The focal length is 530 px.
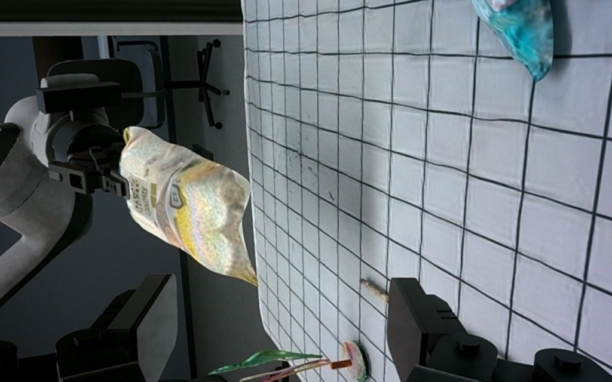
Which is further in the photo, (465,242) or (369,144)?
(369,144)

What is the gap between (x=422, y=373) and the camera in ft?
0.298

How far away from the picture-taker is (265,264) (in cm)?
81.1

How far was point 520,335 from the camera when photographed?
33.0cm

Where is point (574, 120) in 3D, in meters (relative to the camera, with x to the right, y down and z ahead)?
(0.139, -0.037, 0.275)

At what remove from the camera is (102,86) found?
2.069 ft

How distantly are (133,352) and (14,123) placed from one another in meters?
0.679

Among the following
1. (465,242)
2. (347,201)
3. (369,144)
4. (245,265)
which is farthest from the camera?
(347,201)

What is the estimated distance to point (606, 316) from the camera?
0.890 ft

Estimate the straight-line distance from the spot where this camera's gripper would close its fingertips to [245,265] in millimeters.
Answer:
295

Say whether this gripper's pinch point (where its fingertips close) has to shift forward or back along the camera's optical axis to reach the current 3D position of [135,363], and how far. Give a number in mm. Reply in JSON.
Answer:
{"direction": "back", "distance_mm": 63}

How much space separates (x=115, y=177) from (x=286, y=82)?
22.9 centimetres

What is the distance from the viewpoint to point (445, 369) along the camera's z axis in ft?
0.333

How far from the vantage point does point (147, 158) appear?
1.644 feet

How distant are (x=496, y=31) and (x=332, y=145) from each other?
264 mm

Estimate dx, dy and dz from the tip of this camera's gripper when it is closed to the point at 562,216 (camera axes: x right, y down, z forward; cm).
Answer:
(14.6, -2.0, 13.5)

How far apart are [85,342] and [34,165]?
65.7cm

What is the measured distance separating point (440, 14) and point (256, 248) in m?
0.557

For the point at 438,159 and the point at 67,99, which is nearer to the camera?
the point at 438,159

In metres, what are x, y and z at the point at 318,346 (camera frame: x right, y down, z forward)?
(0.016, 0.190, 0.646)

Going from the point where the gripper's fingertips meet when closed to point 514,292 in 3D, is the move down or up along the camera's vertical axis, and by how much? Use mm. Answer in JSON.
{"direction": "down", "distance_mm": 29}

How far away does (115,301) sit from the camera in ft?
0.457

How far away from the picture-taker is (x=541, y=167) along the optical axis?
0.299 metres

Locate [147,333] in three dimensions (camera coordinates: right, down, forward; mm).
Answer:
(-37, 34, 125)

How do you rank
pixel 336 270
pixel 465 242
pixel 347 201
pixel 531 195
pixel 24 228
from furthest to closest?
pixel 24 228 > pixel 336 270 > pixel 347 201 > pixel 465 242 > pixel 531 195

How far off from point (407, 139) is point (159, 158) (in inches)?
9.02

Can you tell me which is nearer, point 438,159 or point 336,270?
point 438,159
